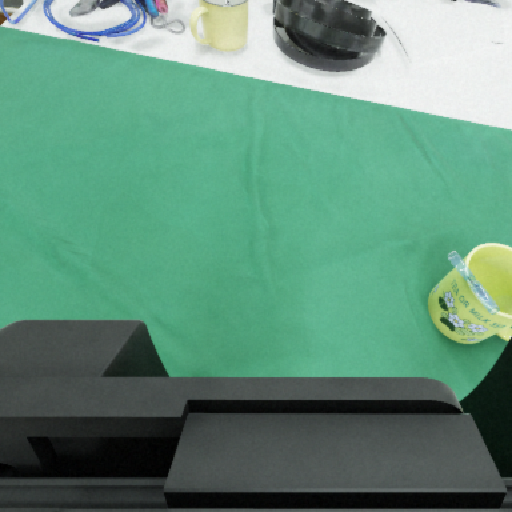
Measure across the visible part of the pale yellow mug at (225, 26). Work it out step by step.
Physical span ~ 10.7 cm
Opposite edges: (189, 26), (248, 26)
Span in the image = 248 - 189 = 59 px
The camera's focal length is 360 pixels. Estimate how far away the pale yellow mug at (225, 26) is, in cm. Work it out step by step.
Depth = focal length * physical span / span in the image = 360 * 10.7 / 59 = 65.3 cm
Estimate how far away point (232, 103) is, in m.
0.590
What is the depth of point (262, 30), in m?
0.746
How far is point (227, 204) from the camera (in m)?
0.490
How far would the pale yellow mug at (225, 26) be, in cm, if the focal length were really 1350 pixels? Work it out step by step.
Depth = focal length * physical span / span in the image = 1350 * 10.7 / 59 = 244.8 cm
